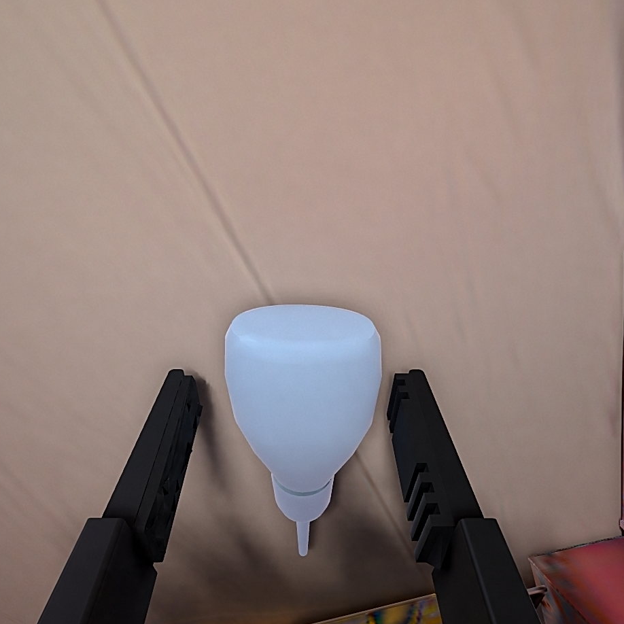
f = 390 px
Prompt: How far away does the white glue bottle seen at <319, 380> sit from the point where this was shot?
Response: Maybe 8.2 centimetres.

Prompt: Find how much deeper point <414, 623> is than point <290, 475> in this image.
Response: 5.9 centimetres behind.

Prompt: Work out how far point <436, 499> is from the camera's viewpoint.
Response: 7.2 centimetres.

Prompt: How much distance separates the camera from point <146, 566>?
Response: About 7.3 centimetres.

Prompt: What's the camera depth reading for point <537, 603>?
Response: Depth: 15.8 centimetres.

Prompt: Give me the range from the camera to point <360, 379>.
Response: Around 8.4 centimetres.

Prompt: Length of the straight line joining point <414, 623> and the white glue bottle seen at <319, 380>?
Response: It comes to 14.3 centimetres.

